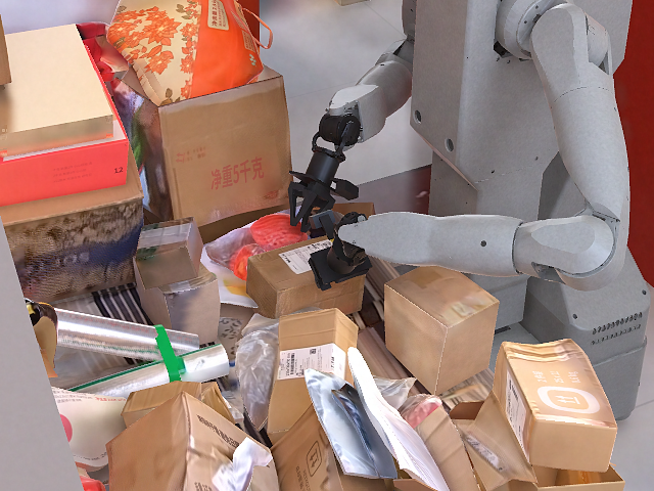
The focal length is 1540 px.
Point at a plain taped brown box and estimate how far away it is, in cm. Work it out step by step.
Location: (422, 330)
Endpoints: (385, 330), (494, 330)
Size in pixels = 494 - 385 = 109 px
True size ~ 21.2 cm
Distance = focal length * true size / size in pixels = 1540 * 21.2 / 109 = 299.5 cm
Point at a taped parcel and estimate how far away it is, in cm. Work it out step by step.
Location: (558, 432)
Endpoints: (511, 426), (600, 385)
Size in pixels = sqrt((600 - 511)**2 + (426 - 385)**2) = 98 px
True size ~ 15.0 cm
Distance = focal length * true size / size in pixels = 1540 * 15.0 / 98 = 235.7 cm
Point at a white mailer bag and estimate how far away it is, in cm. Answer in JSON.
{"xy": [414, 451], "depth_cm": 244.0}
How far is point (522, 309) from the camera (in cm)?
333.4
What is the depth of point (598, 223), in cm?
255.2
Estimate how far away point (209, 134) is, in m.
3.086
